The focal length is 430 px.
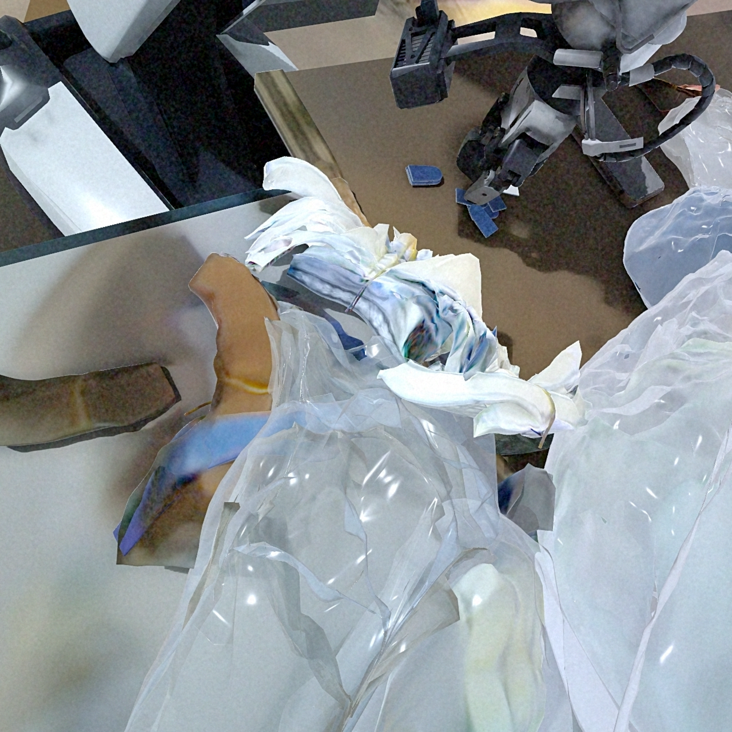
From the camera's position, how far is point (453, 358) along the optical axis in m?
0.302

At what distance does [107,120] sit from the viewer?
902 mm

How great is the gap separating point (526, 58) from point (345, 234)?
17.89 inches

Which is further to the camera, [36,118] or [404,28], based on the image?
[36,118]

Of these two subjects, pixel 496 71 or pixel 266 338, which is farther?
pixel 496 71

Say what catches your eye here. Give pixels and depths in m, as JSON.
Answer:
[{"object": "clear bag", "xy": [337, 568], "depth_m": 0.183}]

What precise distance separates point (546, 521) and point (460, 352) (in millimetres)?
141

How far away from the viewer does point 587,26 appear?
0.262 metres

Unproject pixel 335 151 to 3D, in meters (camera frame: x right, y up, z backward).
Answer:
(-0.031, 0.214, -0.432)

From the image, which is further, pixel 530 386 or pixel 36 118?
pixel 36 118

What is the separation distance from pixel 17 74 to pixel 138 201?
0.293m

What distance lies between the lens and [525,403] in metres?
0.290

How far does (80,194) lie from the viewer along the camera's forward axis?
716 mm

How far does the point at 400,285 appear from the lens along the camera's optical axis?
32.3cm

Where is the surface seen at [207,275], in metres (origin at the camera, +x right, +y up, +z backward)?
(-0.111, 0.063, -0.304)

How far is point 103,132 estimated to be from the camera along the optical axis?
2.425 feet

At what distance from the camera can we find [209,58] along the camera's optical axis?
770 mm

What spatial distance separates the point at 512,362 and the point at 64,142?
0.808m
